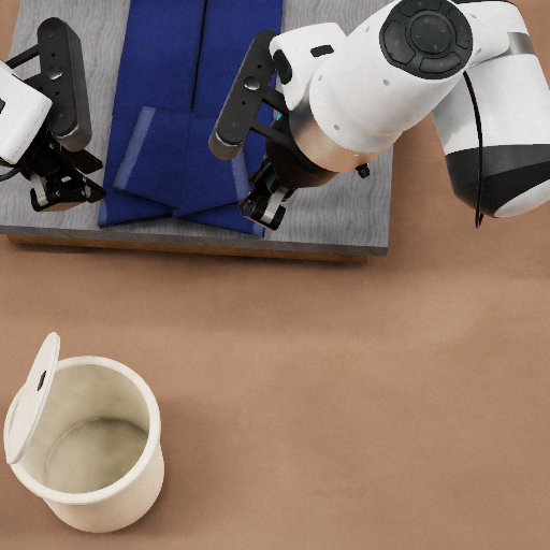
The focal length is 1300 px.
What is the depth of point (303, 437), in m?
1.31
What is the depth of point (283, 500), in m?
1.29
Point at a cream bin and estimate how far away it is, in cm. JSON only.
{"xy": [96, 431], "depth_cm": 132.0}
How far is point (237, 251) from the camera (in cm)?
140.5
